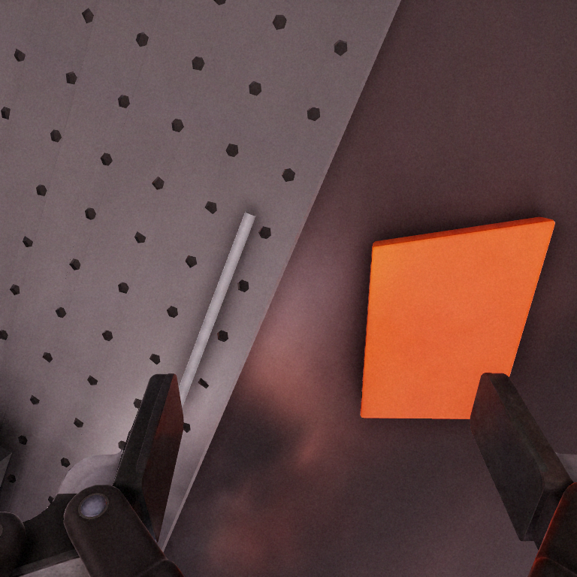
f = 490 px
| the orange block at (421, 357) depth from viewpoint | 19.8 centimeters |
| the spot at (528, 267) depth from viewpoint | 18.2 centimeters |
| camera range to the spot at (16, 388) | 24.6 centimeters |
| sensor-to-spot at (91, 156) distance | 21.2 centimeters |
